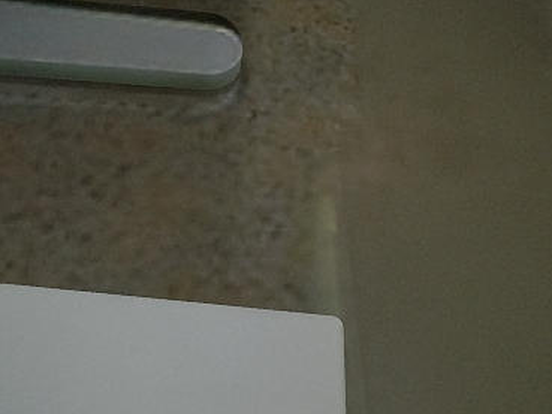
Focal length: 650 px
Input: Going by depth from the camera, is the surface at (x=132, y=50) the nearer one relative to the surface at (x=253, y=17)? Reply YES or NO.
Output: YES
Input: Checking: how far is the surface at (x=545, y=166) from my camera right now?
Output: The camera is 57.6 cm from the surface at (x=545, y=166).
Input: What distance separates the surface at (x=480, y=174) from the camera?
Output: Its depth is about 56.0 cm.
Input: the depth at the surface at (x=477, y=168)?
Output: I'd estimate 56.3 cm.
